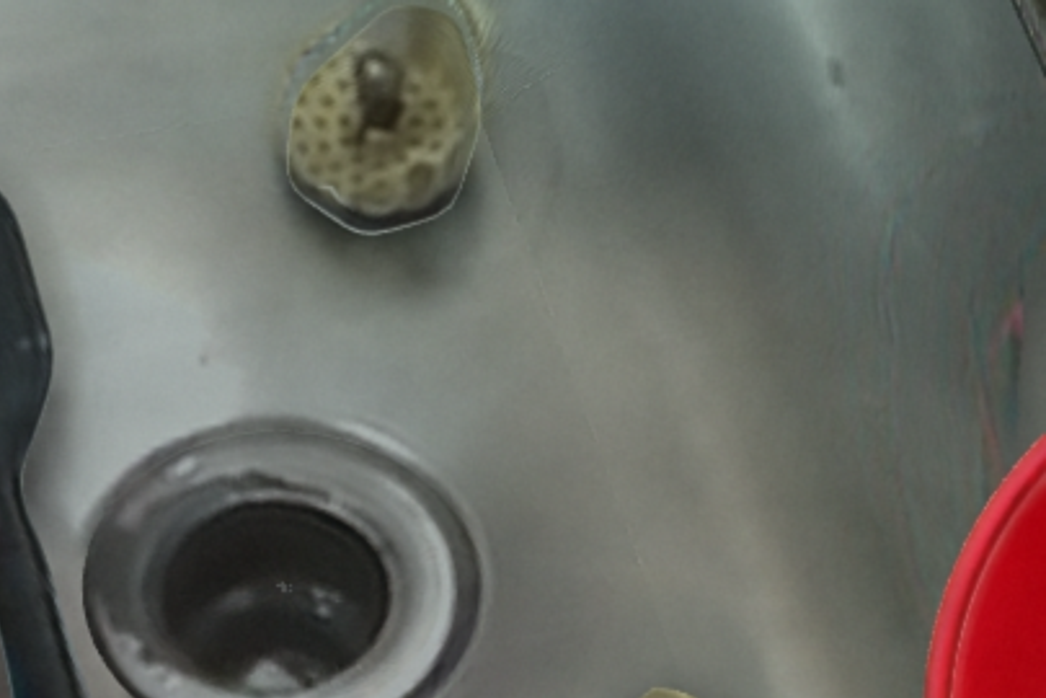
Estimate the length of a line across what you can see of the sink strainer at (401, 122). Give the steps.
Real span: about 4.6 cm
Edge pixels: (302, 89), (474, 146)
Apparent span = sqrt((474 - 302)^2 + (146 - 89)^2) = 181 px
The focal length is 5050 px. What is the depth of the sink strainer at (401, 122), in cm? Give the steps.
Distance from the camera = focal length * real span / apparent span = 5050 * 4.6 / 181 = 128.3 cm
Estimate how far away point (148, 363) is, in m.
1.232
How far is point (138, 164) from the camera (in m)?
1.268
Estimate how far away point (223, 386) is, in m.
1.227
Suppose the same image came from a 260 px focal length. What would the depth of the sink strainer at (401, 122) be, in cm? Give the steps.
Distance from the camera = focal length * real span / apparent span = 260 * 4.6 / 181 = 6.6 cm
